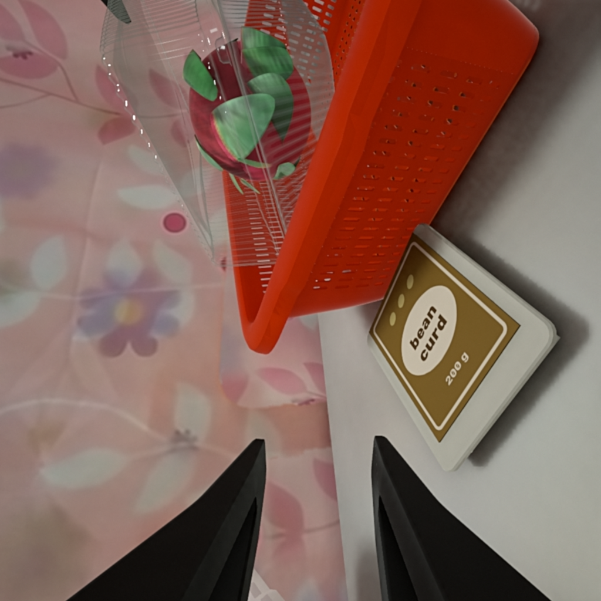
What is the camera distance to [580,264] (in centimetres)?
16.5

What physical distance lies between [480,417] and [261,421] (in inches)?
9.41

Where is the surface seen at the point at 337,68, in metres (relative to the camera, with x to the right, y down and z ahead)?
(0.039, -0.245, 0.406)

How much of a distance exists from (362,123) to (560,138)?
0.097m

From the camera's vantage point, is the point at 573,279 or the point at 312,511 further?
the point at 312,511

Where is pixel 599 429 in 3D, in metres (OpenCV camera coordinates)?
(0.120, 0.052, 0.154)

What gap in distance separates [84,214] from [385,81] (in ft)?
1.238

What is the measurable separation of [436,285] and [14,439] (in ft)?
1.149

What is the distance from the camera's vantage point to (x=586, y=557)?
156 millimetres

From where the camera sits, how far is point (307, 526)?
1.167 feet

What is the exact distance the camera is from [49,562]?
0.943 ft

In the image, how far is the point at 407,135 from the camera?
7.67 inches

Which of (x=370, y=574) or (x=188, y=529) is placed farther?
(x=370, y=574)

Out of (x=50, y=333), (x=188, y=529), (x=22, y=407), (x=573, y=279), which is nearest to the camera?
(x=188, y=529)

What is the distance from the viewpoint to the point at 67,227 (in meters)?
0.406

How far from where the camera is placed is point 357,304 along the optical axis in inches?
11.42

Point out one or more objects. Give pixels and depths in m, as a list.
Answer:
- bean curd package [447,360]: 0.207 m

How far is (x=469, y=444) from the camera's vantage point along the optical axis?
0.190 metres
